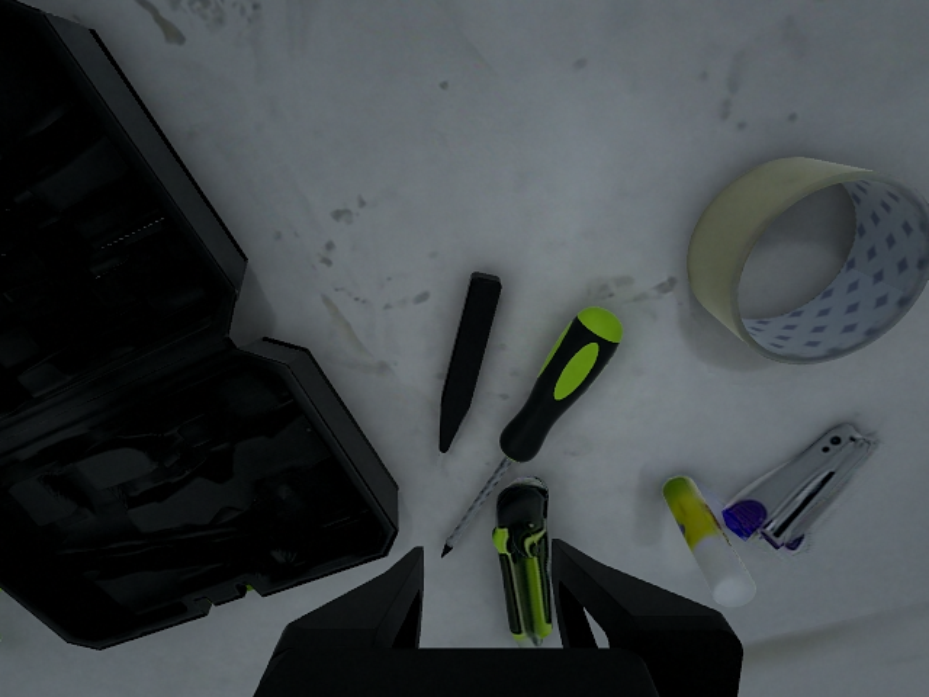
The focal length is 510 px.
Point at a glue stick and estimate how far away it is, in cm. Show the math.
Location: (688, 520)
Edge pixels: (677, 524), (709, 507)
Span in the image = √((709 − 677)² + (524 − 507)²) = 36 px
Physical span ≈ 2.1 cm
Distance = focal length × physical span ÷ span in the image = 510 × 2.1 ÷ 36 = 29.8 cm
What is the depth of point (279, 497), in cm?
32.4
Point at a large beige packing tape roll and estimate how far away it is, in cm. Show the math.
Location: (727, 243)
Edge pixels: (807, 158), (807, 364)
Span in the image = 364 − 158 = 206 px
Physical span ≈ 9.1 cm
Distance = focal length × physical span ÷ span in the image = 510 × 9.1 ÷ 206 = 22.5 cm
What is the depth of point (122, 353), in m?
0.253
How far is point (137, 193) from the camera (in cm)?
22.8
